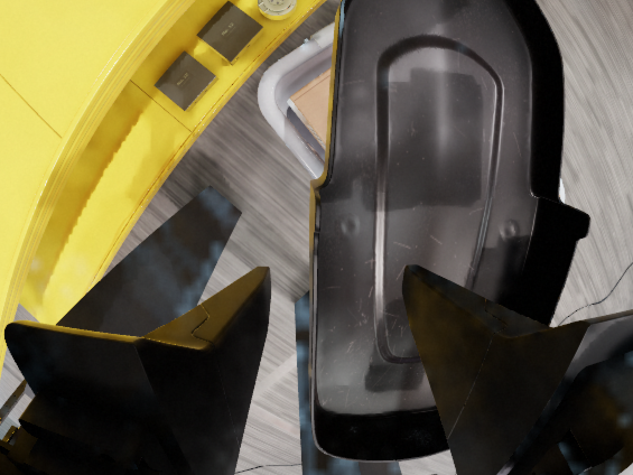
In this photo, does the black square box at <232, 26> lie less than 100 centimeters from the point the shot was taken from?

Yes

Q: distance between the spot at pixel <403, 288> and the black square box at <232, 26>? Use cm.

78 centimeters

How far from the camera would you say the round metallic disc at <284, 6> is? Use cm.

About 65 centimeters from the camera.

